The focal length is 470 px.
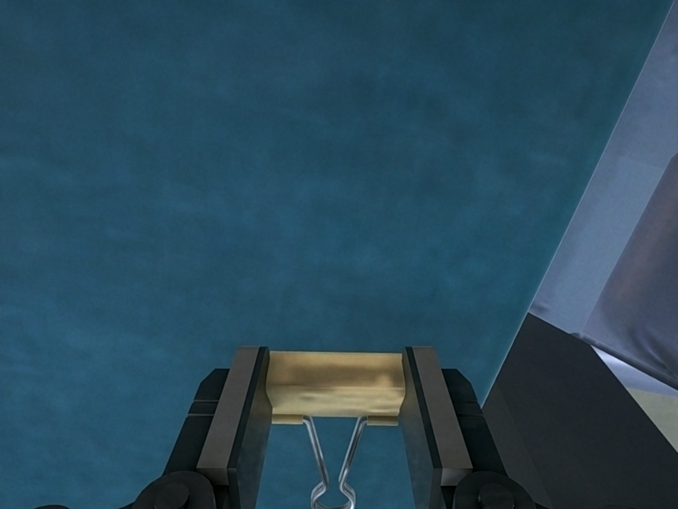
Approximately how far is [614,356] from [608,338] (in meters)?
0.015

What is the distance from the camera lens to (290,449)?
0.644 ft

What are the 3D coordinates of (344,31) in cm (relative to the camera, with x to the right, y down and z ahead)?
(0.2, -6.2, 13.0)

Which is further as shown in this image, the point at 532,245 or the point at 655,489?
the point at 655,489

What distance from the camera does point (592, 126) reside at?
141 millimetres

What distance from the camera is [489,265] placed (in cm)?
16.0

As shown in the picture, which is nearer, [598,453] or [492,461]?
[492,461]

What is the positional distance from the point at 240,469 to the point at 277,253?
0.281ft

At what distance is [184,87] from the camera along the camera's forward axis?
13.6 cm

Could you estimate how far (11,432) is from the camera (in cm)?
19.3

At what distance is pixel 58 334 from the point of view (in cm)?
17.2

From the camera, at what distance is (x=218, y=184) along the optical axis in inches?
5.84

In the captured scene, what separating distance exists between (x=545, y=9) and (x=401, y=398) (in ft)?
0.361

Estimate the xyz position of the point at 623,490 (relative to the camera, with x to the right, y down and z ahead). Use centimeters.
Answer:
(19.9, 16.5, 32.9)

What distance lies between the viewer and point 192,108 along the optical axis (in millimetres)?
139

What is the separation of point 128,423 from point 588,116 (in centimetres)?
20.0

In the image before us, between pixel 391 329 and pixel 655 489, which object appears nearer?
pixel 391 329

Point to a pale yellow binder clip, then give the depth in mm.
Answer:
(294, 373), 111 mm
